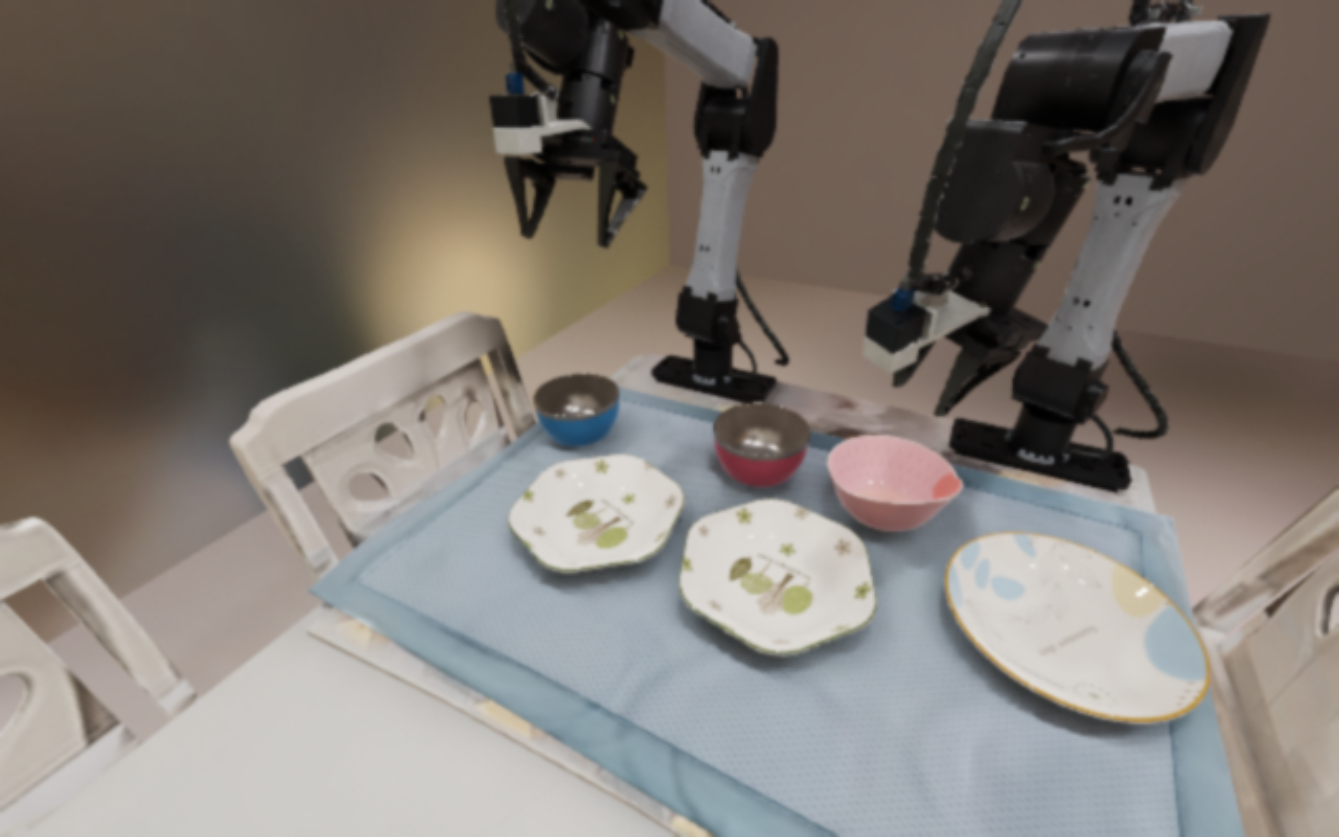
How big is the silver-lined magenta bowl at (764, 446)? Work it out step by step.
Actual size ~ 12.1 cm
Edge pixels: (713, 445), (807, 445)
Size in pixels = 807 - 713 = 94 px
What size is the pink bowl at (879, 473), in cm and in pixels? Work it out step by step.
Actual size ~ 13.4 cm
Edge pixels: (851, 437), (928, 520)
Size in pixels = sqrt((928 - 851)**2 + (520 - 437)**2) = 113 px
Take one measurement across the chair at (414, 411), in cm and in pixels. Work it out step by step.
Actual size ~ 37.0 cm
Edge pixels: (265, 506), (512, 350)
Size in pixels = sqrt((512 - 265)**2 + (506 - 350)**2) = 292 px
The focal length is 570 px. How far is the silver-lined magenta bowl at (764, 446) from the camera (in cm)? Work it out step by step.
Depth = focal length * actual size / size in pixels = 570 * 12.1 / 94 = 73.4 cm
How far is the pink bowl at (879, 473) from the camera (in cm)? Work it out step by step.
Depth = focal length * actual size / size in pixels = 570 * 13.4 / 113 = 67.6 cm
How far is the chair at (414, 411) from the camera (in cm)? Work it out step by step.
Depth = focal length * actual size / size in pixels = 570 * 37.0 / 292 = 72.2 cm
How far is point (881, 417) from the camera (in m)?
0.842
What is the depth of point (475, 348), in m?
0.808
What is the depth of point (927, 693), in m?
0.480
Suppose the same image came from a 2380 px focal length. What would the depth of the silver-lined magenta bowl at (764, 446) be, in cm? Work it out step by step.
Depth = focal length * actual size / size in pixels = 2380 * 12.1 / 94 = 306.4 cm
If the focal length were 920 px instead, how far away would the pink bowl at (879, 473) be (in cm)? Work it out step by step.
Depth = focal length * actual size / size in pixels = 920 * 13.4 / 113 = 109.1 cm
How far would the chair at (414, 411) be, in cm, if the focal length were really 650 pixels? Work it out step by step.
Depth = focal length * actual size / size in pixels = 650 * 37.0 / 292 = 82.4 cm
